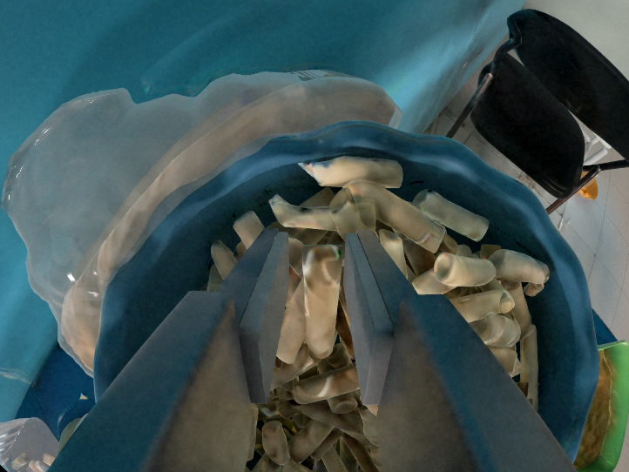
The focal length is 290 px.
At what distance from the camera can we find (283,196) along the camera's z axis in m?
0.147

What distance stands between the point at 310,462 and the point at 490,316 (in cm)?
13.5

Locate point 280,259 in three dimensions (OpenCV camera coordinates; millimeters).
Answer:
(-8, 5, 68)

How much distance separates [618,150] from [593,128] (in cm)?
10.2

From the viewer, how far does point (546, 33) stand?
1.142ft

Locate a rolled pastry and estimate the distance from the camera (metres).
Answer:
(317, 256), 0.087 metres

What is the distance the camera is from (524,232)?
0.117m

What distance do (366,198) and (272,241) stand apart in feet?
0.192

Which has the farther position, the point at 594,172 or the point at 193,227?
the point at 594,172

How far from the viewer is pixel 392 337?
4.0 centimetres

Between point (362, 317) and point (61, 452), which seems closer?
point (61, 452)

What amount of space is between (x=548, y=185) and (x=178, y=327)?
2.861 ft

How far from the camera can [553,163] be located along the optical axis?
0.604 metres

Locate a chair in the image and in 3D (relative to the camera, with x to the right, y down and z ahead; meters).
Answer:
(539,89), at (0.766, -0.504, 0.695)

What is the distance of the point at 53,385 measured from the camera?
0.556ft

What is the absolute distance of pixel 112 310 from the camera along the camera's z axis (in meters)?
0.100

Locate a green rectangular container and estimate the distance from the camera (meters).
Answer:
[617, 356], 0.129 meters

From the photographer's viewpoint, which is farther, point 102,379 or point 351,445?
point 351,445

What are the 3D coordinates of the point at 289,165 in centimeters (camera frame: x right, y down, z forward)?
(-1.1, -3.1, 12.6)

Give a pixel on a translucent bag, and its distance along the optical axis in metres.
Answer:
(158, 157), 0.101 metres

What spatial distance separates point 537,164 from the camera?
0.606 m
